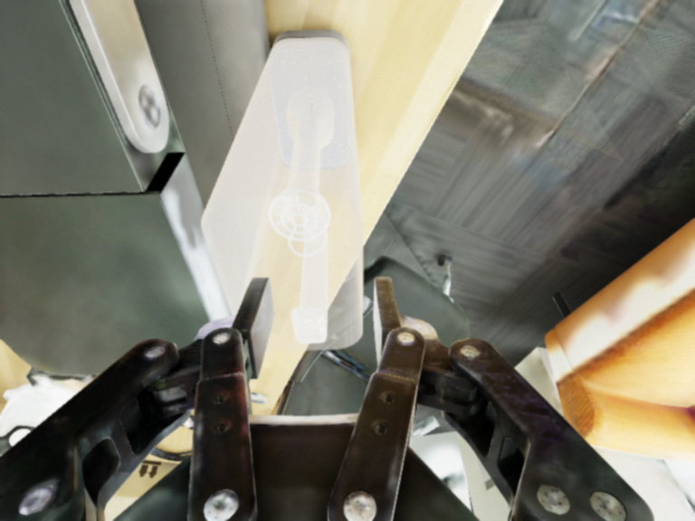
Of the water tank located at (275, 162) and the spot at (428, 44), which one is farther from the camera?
The spot at (428, 44)
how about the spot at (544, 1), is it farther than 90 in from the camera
No
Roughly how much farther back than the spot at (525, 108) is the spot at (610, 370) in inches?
Approx. 8.9 in
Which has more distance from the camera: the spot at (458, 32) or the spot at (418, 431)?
The spot at (418, 431)
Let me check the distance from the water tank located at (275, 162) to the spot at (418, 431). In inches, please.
Approx. 42.4 in
